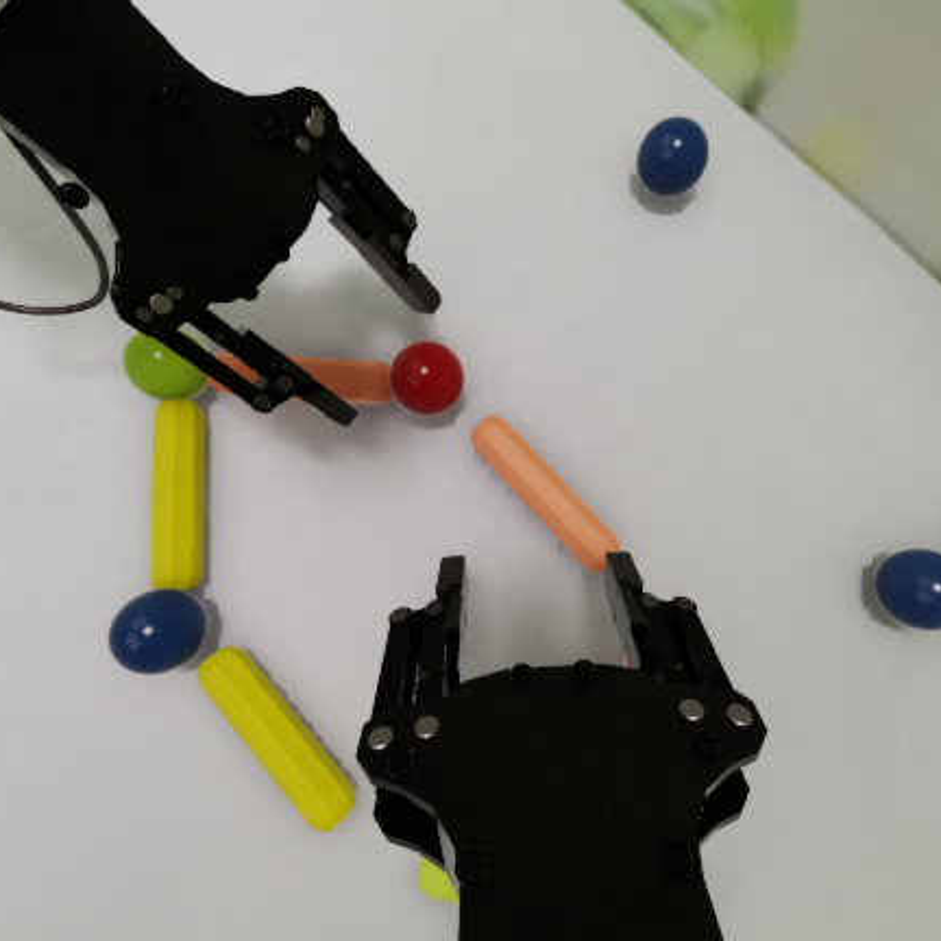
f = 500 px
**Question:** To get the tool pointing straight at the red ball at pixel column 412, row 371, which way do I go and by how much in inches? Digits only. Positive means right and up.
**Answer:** (-1.9, 2.2)

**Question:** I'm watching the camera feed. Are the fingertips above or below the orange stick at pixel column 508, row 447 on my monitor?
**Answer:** below

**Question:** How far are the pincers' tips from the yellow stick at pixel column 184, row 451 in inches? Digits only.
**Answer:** 6.4

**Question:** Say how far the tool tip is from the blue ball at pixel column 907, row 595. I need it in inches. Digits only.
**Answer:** 6.0

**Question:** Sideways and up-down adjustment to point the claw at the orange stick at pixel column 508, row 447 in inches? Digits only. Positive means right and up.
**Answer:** (-0.3, 0.9)

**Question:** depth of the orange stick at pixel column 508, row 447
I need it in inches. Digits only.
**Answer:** 8.7

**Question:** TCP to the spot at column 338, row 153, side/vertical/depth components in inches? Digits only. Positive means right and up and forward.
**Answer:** (-2.5, 5.2, 2.1)

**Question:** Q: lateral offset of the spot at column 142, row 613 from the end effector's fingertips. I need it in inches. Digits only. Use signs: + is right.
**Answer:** -5.9

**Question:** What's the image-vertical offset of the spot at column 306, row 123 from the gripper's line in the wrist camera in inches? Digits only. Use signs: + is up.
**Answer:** 5.4

